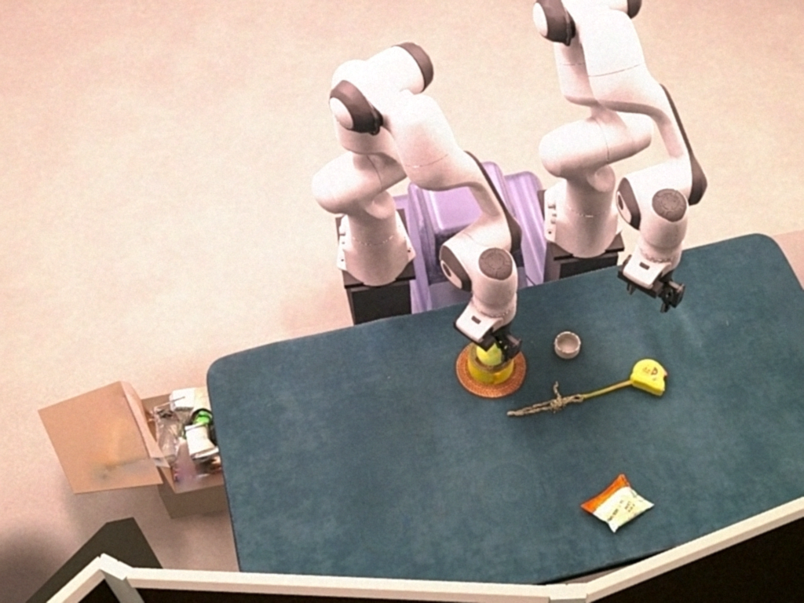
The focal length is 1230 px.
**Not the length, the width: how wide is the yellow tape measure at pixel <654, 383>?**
0.2 feet

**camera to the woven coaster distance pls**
8.9 feet

